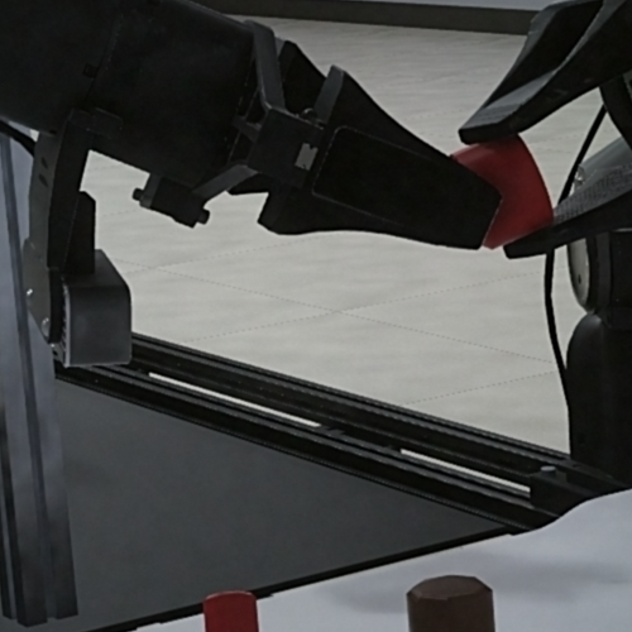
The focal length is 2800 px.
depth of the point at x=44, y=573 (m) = 1.45
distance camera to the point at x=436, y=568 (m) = 1.27
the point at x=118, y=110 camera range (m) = 0.88
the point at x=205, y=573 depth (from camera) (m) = 1.51
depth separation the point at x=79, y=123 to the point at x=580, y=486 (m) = 0.62
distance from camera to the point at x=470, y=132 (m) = 0.93
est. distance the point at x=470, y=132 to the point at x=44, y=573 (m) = 0.58
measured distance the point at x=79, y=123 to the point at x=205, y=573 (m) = 0.66
